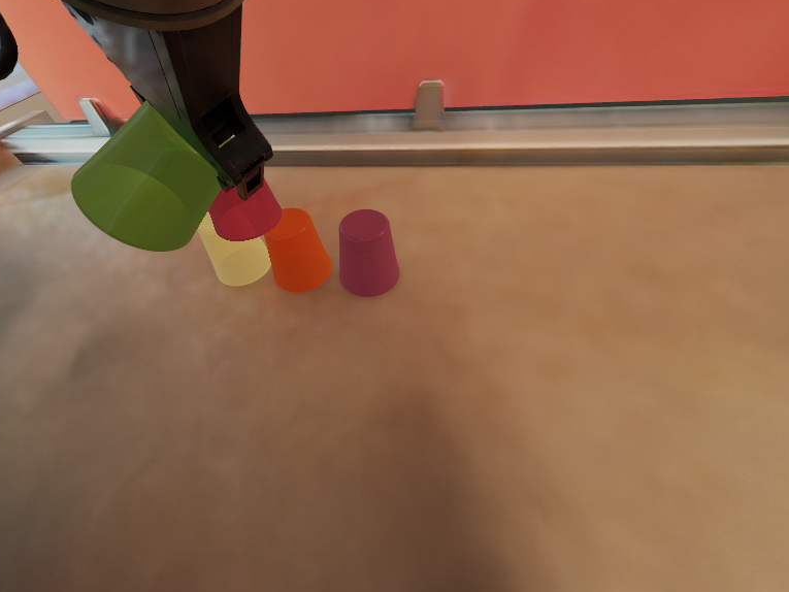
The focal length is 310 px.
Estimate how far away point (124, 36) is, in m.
0.093
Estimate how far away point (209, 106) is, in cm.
11.8
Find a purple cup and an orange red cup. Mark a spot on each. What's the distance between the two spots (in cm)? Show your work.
Purple cup: pixel (367, 256), depth ≈ 32.5 cm
Orange red cup: pixel (301, 262), depth ≈ 35.1 cm
Difference across the image ≈ 7.5 cm
Depth difference = 35.1 - 32.5 = 2.6 cm
Straight-line distance = √(difference across the image² + depth difference²) = √(7.5² + 2.6²) = 7.9 cm
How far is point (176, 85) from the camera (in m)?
0.093
